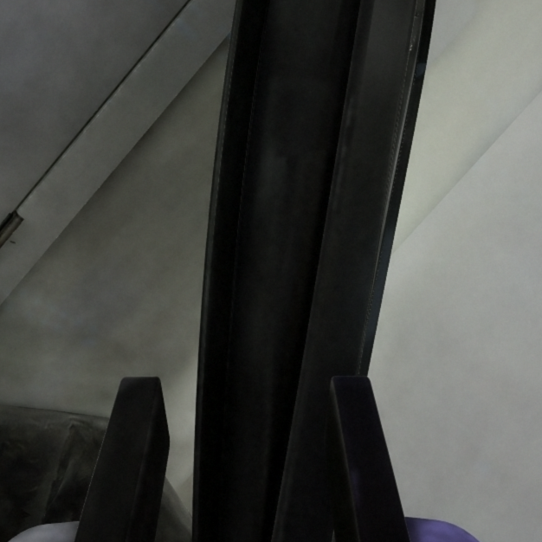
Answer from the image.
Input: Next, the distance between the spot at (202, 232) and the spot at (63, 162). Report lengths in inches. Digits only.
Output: 8
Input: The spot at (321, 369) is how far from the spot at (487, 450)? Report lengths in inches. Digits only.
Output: 31
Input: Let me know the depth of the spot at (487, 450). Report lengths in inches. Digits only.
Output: 31
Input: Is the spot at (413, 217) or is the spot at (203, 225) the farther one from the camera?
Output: spot at (413, 217)
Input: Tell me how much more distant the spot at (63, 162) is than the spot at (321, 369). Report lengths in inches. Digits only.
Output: 14
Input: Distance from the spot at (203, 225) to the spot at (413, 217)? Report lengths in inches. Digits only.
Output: 19
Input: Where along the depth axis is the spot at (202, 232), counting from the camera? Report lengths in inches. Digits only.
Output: 25
